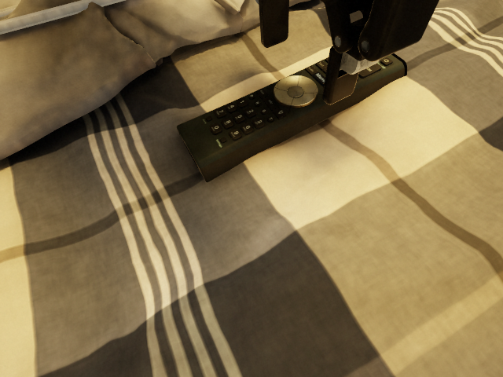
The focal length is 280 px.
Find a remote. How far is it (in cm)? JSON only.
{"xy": [290, 111], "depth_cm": 20.7}
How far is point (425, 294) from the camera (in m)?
0.14
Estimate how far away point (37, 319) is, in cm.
15.7
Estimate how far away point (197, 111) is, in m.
0.24
